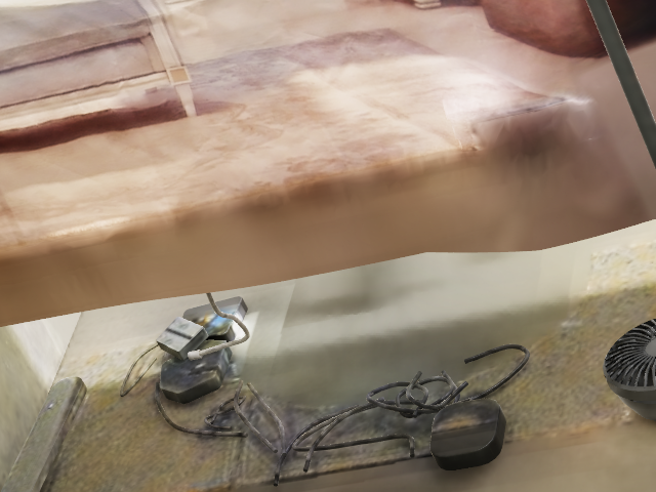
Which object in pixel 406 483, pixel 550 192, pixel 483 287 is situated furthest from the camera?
pixel 483 287

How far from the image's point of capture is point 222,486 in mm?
4061

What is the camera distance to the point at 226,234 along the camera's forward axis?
3.13 m

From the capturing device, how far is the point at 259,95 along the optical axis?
302.0 cm

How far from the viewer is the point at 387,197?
3.04 meters

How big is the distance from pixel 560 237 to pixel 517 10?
1.148ft

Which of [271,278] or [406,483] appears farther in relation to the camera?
[406,483]

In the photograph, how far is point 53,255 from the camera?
10.591ft

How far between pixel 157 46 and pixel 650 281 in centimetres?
131.1

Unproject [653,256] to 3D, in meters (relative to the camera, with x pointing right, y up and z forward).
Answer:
(0.571, -0.019, 4.065)

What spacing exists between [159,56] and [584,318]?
1.25m

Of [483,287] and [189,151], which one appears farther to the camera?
[483,287]

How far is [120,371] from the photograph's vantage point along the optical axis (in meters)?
4.45

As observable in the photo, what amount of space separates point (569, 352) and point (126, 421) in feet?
2.88

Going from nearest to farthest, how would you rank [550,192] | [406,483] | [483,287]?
[550,192]
[406,483]
[483,287]

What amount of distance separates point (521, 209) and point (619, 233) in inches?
46.44

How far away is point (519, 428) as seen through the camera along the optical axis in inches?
152.07

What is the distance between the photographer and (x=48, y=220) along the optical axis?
3191 millimetres

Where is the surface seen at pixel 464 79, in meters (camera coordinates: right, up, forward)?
(0.172, 0.209, 2.913)

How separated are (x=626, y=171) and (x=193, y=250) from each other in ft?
2.00

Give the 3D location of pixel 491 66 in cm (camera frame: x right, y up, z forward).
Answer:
(20.4, 22.4, 288.6)

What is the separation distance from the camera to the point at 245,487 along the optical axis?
13.234ft
